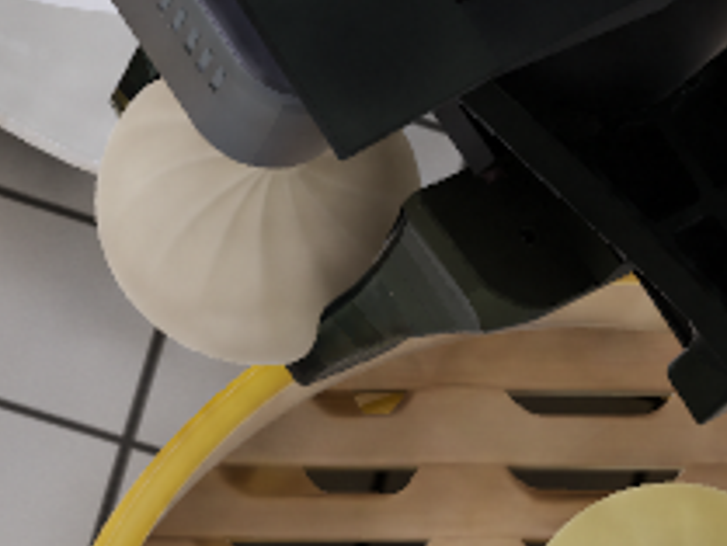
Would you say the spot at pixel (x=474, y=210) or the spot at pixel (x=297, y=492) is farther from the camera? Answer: The spot at pixel (x=297, y=492)
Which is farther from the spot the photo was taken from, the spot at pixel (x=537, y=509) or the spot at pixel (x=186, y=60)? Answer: The spot at pixel (x=537, y=509)
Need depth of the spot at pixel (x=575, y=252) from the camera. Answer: Around 65.8cm
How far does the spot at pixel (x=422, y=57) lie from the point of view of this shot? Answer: Around 58.2cm
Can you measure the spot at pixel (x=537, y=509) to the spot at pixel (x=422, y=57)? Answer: Around 23.3cm
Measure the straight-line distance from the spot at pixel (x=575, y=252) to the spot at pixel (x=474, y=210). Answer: Around 1.7cm
